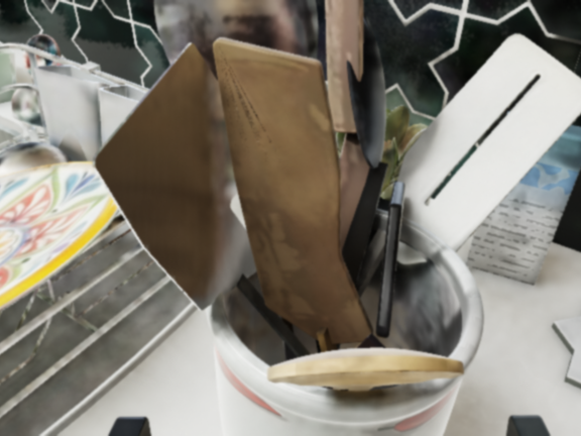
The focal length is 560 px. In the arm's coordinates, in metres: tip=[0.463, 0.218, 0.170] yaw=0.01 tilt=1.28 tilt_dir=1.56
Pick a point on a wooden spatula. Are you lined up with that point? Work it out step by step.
Wooden spatula: pixel (282, 191)
Spot straight below the gripper: below the picture
Offset right in the picture: about -0.019 m
Offset up in the picture: about 0.120 m
Picture right, in the arm's axes = (cos(yaw), sin(yaw)) = (cos(0.01), sin(0.01)) = (1.000, 0.010)
Picture up, in the arm's axes = (-sin(yaw), cos(yaw)) = (-0.010, 1.000)
Move = offset right * picture right + offset up * picture up = -0.019 * (1.000, 0.010) + 0.120 * (-0.010, 1.000) = (-0.020, 0.120) m
Target = tip + move = (0.463, 0.218) + (-0.020, 0.120) = (0.443, 0.338) m
Length of the move = sqrt((-0.020)^2 + 0.120^2) = 0.122 m
Lined up (within 0.02 m)? 0.122 >= 0.02, so no
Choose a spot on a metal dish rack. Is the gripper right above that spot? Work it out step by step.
Metal dish rack: pixel (92, 338)
Spot straight below the gripper: below the picture
Offset right in the picture: about -0.166 m
Offset up in the picture: about 0.188 m
Picture right, in the arm's axes = (cos(yaw), sin(yaw)) = (cos(0.01), sin(0.01)) = (1.000, 0.010)
Picture up, in the arm's axes = (-sin(yaw), cos(yaw)) = (-0.010, 1.000)
Move = offset right * picture right + offset up * picture up = -0.166 * (1.000, 0.010) + 0.188 * (-0.010, 1.000) = (-0.168, 0.186) m
Target = tip + move = (0.463, 0.218) + (-0.168, 0.186) = (0.295, 0.404) m
Length of the move = sqrt((-0.168)^2 + 0.186^2) = 0.251 m
Lined up (within 0.02 m)? 0.251 >= 0.02, so no
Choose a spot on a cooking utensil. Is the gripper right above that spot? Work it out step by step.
Cooking utensil: pixel (183, 133)
Spot straight below the gripper: below the picture
Offset right in the picture: about -0.057 m
Offset up in the picture: about 0.105 m
Picture right, in the arm's axes = (cos(yaw), sin(yaw)) = (cos(0.01), sin(0.01)) = (1.000, 0.010)
Picture up, in the arm's axes = (-sin(yaw), cos(yaw)) = (-0.010, 1.000)
Move = offset right * picture right + offset up * picture up = -0.057 * (1.000, 0.010) + 0.105 * (-0.010, 1.000) = (-0.058, 0.104) m
Target = tip + move = (0.463, 0.218) + (-0.058, 0.104) = (0.405, 0.322) m
Length of the move = sqrt((-0.058)^2 + 0.104^2) = 0.119 m
Lined up (within 0.02 m)? 0.119 >= 0.02, so no
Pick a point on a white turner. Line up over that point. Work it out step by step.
White turner: pixel (433, 150)
Spot straight below the gripper: below the picture
Offset right in the picture: about 0.067 m
Offset up in the picture: about 0.206 m
Picture right, in the arm's axes = (cos(yaw), sin(yaw)) = (cos(0.01), sin(0.01)) = (1.000, 0.010)
Picture up, in the arm's axes = (-sin(yaw), cos(yaw)) = (-0.010, 1.000)
Move = offset right * picture right + offset up * picture up = 0.067 * (1.000, 0.010) + 0.206 * (-0.010, 1.000) = (0.065, 0.207) m
Target = tip + move = (0.463, 0.218) + (0.065, 0.207) = (0.528, 0.425) m
Length of the move = sqrt(0.065^2 + 0.207^2) = 0.217 m
Lined up already (within 0.02 m)? 0.217 >= 0.02, so no
